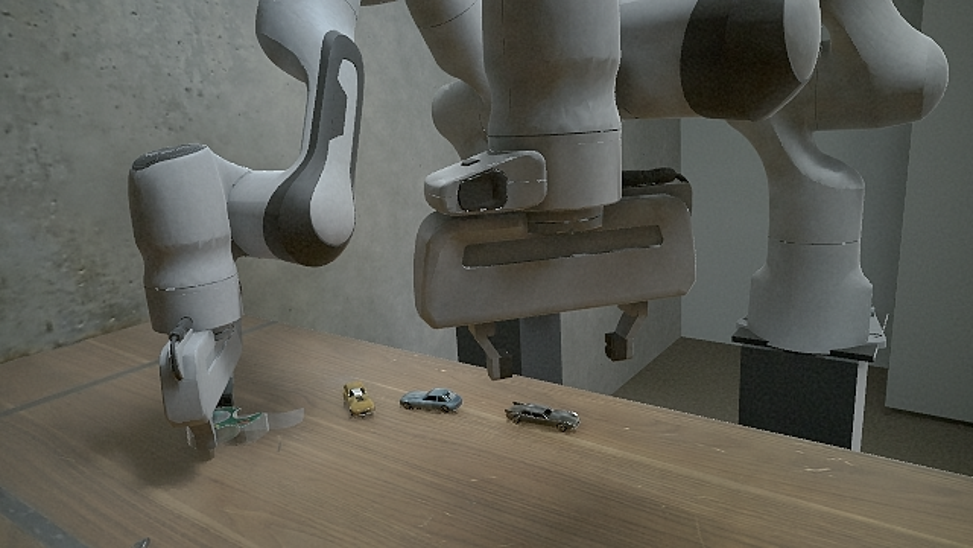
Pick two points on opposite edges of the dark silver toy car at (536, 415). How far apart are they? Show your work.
Physical size ≈ 8.0 cm
Edges: (505, 410), (578, 423)
Size in pixels = sqrt((578 - 505)^2 + (423 - 410)^2) = 74 px
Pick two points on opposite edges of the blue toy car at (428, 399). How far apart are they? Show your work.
Physical size ≈ 7.2 cm
Edges: (402, 396), (463, 403)
Size in pixels = sqrt((463 - 402)^2 + (403 - 396)^2) = 61 px
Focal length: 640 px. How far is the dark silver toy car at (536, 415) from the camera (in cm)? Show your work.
Distance = focal length * physical size / size in pixels = 640 * 8.0 / 74 = 69.2 cm
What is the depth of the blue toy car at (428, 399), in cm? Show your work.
Distance = focal length * physical size / size in pixels = 640 * 7.2 / 61 = 75.5 cm
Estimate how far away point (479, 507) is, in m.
0.545
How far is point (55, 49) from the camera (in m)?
1.004
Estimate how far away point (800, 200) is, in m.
0.807
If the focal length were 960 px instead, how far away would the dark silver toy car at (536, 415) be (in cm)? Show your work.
Distance = focal length * physical size / size in pixels = 960 * 8.0 / 74 = 103.8 cm
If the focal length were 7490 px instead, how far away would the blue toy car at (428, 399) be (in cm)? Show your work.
Distance = focal length * physical size / size in pixels = 7490 * 7.2 / 61 = 884.1 cm
